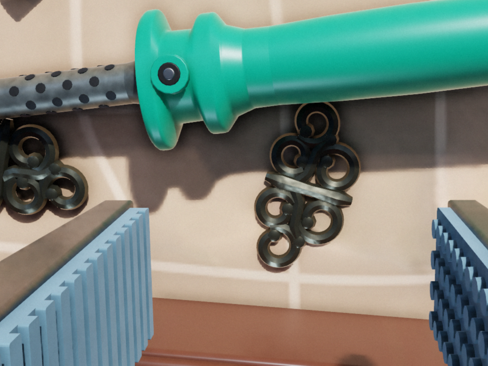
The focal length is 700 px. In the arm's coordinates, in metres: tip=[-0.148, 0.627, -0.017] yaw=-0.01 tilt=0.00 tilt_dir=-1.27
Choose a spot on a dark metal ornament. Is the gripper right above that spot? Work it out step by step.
Dark metal ornament: at (330, 199)
Going straight down, the gripper lands at: (297, 192)
Offset right in the image ≈ 0.008 m
Offset up in the image ≈ -0.002 m
Image right, in the arm's axes = (cos(yaw), sin(yaw)) = (cos(-0.01), sin(-0.01)) = (1.000, -0.010)
Image up, in the arm's axes = (-sin(yaw), cos(yaw)) = (0.010, 1.000)
Move = offset right × image right + offset up × image up = 0.008 × (1.000, -0.010) + (-0.002) × (0.010, 1.000) = (0.008, -0.002) m
New position = tip + move = (-0.148, 0.627) + (0.008, -0.002) = (-0.140, 0.625) m
Length of the move = √(0.008² + (-0.002)²) = 0.008 m
Lined up (within 0.02 m)? 0.008 < 0.02, so yes
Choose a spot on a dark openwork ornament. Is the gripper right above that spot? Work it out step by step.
Dark openwork ornament: at (29, 169)
Going straight down, the gripper lands at: (297, 192)
Offset right in the image ≈ -0.069 m
Offset up in the image ≈ 0.006 m
Image right, in the arm's axes = (cos(yaw), sin(yaw)) = (cos(-0.01), sin(-0.01)) = (1.000, -0.010)
Image up, in the arm's axes = (-sin(yaw), cos(yaw)) = (0.010, 1.000)
Move = offset right × image right + offset up × image up = -0.069 × (1.000, -0.010) + 0.006 × (0.010, 1.000) = (-0.069, 0.007) m
New position = tip + move = (-0.148, 0.627) + (-0.069, 0.007) = (-0.217, 0.634) m
Length of the move = √((-0.069)² + 0.007²) = 0.069 m
Lined up (within 0.02 m)? 0.069 ≥ 0.02, so no
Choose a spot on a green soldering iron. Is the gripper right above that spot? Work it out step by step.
Green soldering iron: at (232, 61)
Going straight down, the gripper lands at: (297, 192)
Offset right in the image ≈ -0.014 m
Offset up in the image ≈ 0.034 m
Image right, in the arm's axes = (cos(yaw), sin(yaw)) = (cos(-0.01), sin(-0.01)) = (1.000, -0.010)
Image up, in the arm's axes = (-sin(yaw), cos(yaw)) = (0.010, 1.000)
Move = offset right × image right + offset up × image up = -0.014 × (1.000, -0.010) + 0.034 × (0.010, 1.000) = (-0.014, 0.034) m
New position = tip + move = (-0.148, 0.627) + (-0.014, 0.034) = (-0.162, 0.661) m
Length of the move = √((-0.014)² + 0.034²) = 0.037 m
Lined up (within 0.02 m)? 0.037 ≥ 0.02, so no
